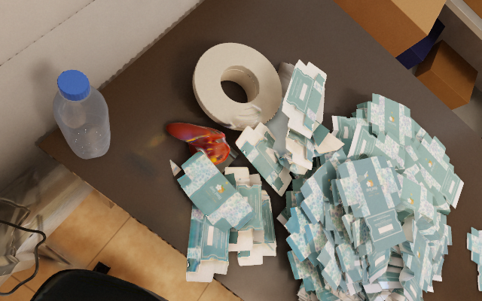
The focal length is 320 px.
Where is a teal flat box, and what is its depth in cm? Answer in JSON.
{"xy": [376, 198], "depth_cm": 57.1}
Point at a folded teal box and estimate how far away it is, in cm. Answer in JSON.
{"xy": [204, 193], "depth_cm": 53.8}
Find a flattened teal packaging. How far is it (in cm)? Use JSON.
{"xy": [207, 243], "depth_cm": 53.0}
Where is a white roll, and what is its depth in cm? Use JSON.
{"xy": [239, 76], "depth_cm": 62.7}
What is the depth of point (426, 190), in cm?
66.1
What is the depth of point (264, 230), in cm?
57.4
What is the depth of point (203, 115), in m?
0.607
